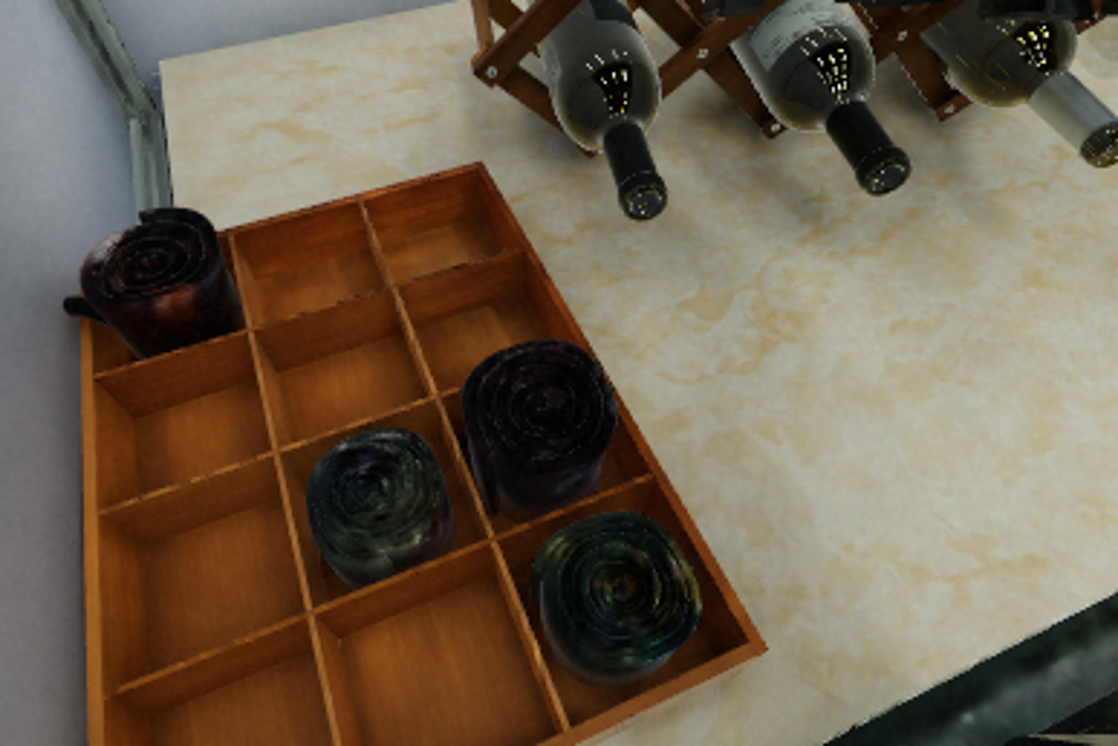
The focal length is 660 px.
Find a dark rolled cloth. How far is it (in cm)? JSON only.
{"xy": [622, 626], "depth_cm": 27.7}
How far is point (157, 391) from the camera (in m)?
0.386
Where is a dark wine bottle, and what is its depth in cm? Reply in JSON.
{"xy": [804, 39], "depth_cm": 45.0}
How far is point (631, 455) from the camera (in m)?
0.347
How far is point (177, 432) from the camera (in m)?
0.390
